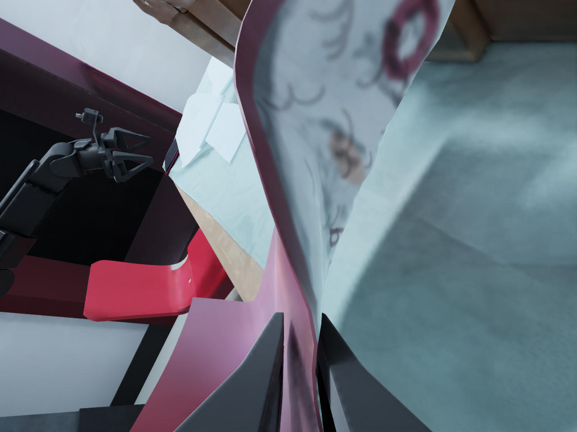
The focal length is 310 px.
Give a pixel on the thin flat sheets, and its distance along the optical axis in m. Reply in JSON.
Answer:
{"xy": [189, 129], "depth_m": 0.594}

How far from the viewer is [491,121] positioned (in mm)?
204

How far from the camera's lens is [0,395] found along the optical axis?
1.382 m

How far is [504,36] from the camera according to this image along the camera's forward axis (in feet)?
0.684

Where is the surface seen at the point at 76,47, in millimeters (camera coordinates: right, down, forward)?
(-728, -583, 1063)

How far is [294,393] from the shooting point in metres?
0.095

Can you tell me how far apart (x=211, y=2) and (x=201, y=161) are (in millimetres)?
287

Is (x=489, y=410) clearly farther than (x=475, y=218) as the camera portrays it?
No

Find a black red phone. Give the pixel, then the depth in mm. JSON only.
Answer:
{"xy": [173, 148], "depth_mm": 754}

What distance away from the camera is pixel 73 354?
4.842ft

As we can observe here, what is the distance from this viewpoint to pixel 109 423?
45.2cm

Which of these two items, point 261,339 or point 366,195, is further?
point 366,195

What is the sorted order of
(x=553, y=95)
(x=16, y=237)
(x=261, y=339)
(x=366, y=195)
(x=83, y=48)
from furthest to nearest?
1. (x=83, y=48)
2. (x=16, y=237)
3. (x=366, y=195)
4. (x=553, y=95)
5. (x=261, y=339)

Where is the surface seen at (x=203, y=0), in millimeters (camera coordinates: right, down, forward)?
(-97, -247, 354)

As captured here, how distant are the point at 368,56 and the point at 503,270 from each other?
0.143 m

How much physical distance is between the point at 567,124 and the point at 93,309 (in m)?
1.051

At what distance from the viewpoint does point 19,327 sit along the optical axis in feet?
4.309

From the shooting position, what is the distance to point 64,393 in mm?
1528

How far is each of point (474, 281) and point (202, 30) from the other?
0.468m
